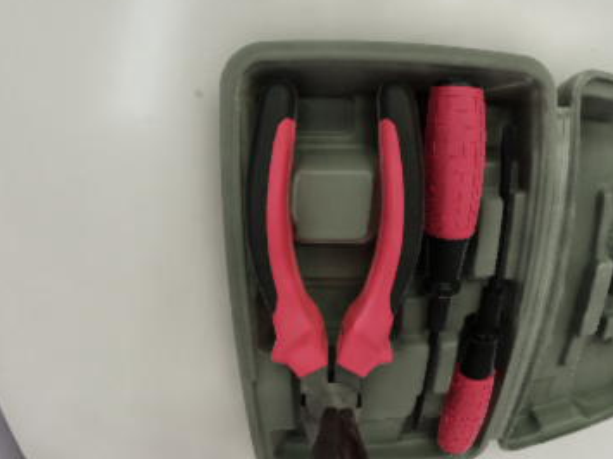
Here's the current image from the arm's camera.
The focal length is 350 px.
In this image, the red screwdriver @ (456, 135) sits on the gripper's right.
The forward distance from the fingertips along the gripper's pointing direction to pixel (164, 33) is 3 cm.
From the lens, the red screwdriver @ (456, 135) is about 11 cm away.
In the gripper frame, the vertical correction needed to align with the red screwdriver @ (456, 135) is 11 cm up.
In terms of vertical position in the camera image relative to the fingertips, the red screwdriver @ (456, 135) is further up.
